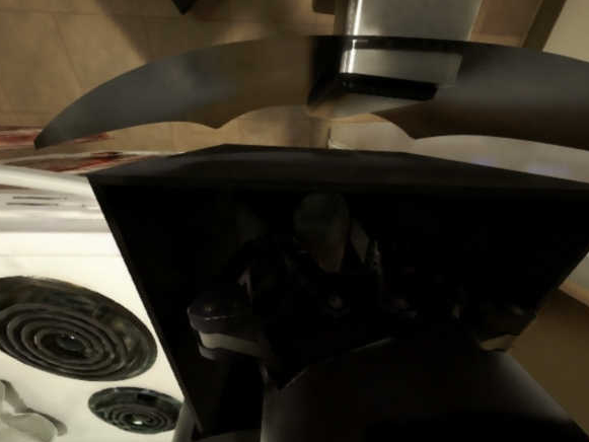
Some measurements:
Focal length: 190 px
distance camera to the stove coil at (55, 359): 273 millimeters.
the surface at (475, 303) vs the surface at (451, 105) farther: The surface at (451, 105).
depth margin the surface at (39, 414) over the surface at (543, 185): 291 millimeters.
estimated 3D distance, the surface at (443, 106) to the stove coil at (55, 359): 548 millimeters.
